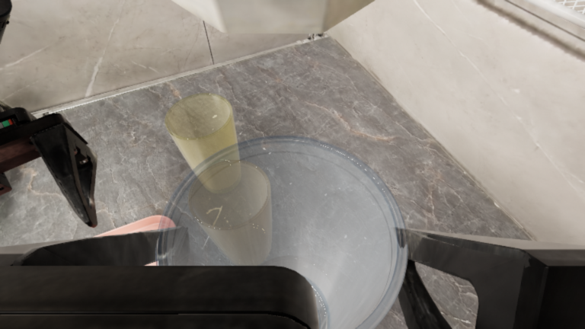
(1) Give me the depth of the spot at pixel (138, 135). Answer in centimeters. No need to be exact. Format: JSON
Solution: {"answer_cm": 57}
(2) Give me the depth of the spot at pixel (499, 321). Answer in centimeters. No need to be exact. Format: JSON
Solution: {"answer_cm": 6}
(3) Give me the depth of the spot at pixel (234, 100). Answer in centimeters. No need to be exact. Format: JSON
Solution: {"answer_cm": 62}
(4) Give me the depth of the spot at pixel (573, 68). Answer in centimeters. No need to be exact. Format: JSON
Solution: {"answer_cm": 33}
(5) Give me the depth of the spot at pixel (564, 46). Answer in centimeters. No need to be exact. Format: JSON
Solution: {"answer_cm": 33}
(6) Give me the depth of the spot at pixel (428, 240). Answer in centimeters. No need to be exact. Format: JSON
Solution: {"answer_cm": 9}
